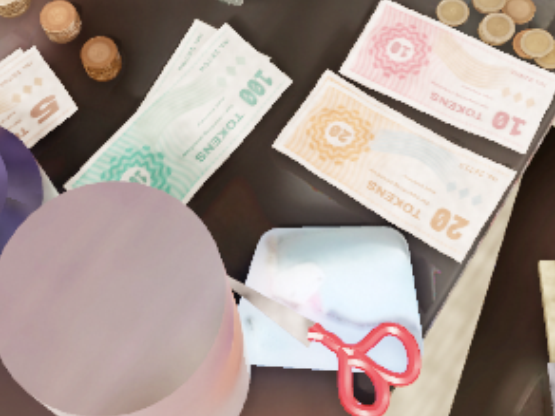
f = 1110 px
the red note @ (428,61) max extent = 13.5 cm
max dimension of the orange note @ (331,137) = 14.1 cm
camera proximity the red note @ (428,61) vs the tall glossy cylinder @ (139,356) = the tall glossy cylinder
the orange note @ (331,137) observed depth = 76.1 cm
